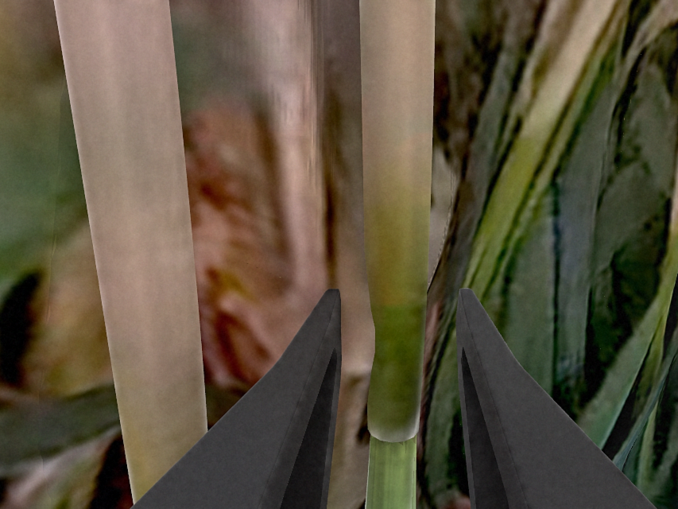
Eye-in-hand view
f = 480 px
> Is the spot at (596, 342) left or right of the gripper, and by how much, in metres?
0.086 right
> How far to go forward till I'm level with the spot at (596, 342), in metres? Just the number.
0.041
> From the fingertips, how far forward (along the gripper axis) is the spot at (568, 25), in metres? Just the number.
0.080
